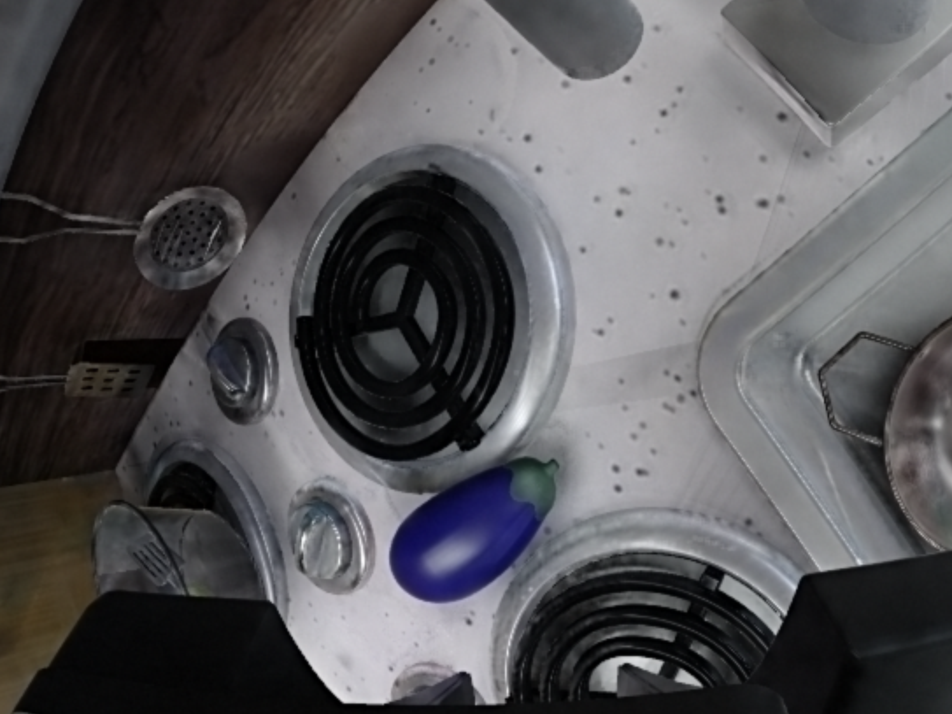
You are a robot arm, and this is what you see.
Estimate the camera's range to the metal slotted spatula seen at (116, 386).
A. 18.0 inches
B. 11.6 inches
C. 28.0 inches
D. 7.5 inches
B. 11.6 inches
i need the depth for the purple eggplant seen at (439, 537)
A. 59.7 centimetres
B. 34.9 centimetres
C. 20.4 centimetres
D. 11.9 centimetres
C. 20.4 centimetres
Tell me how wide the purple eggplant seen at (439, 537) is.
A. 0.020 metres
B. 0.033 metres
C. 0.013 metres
B. 0.033 metres
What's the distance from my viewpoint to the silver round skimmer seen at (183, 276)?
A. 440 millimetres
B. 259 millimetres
B. 259 millimetres
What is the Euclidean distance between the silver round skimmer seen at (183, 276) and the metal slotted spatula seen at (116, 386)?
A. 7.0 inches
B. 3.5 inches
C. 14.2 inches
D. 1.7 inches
B. 3.5 inches
